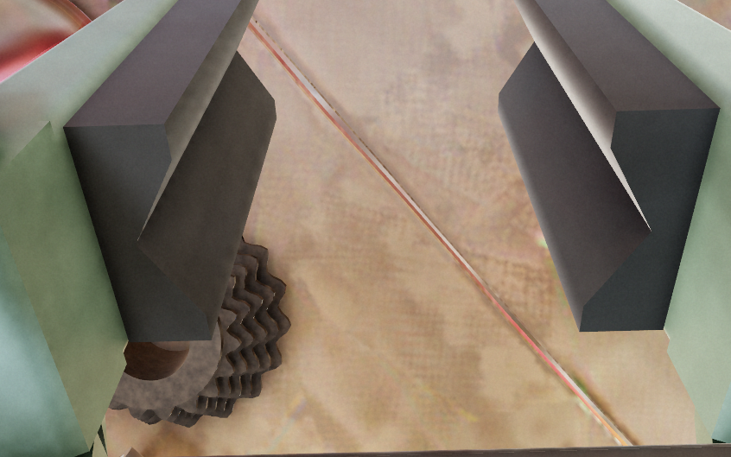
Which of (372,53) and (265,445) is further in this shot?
(265,445)

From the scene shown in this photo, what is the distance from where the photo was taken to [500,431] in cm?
22.8

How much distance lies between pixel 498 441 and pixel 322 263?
0.084 m

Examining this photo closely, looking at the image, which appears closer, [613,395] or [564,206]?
[564,206]

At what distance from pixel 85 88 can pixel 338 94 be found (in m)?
0.158

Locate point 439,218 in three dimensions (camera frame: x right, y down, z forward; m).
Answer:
(0.023, -0.003, 0.217)

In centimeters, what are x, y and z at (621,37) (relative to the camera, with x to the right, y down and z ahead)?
(2.4, -1.8, 6.4)

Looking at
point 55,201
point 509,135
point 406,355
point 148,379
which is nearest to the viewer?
point 55,201

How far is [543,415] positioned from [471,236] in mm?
65

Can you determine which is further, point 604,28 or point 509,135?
point 509,135

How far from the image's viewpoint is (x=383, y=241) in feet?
0.716

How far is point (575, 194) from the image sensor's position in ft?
0.226

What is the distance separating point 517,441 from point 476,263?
0.063 meters

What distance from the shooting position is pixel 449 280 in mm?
220

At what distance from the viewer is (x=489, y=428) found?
228mm

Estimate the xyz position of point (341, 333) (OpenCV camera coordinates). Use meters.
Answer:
(-0.008, 0.034, 0.224)

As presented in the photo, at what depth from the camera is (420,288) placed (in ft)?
0.723

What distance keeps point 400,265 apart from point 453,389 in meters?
0.045

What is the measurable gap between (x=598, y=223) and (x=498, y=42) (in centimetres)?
15.6

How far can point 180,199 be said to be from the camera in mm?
66

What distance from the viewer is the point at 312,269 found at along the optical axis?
0.723 ft

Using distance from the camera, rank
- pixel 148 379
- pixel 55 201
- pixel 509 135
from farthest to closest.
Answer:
pixel 148 379, pixel 509 135, pixel 55 201

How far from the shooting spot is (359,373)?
226 millimetres
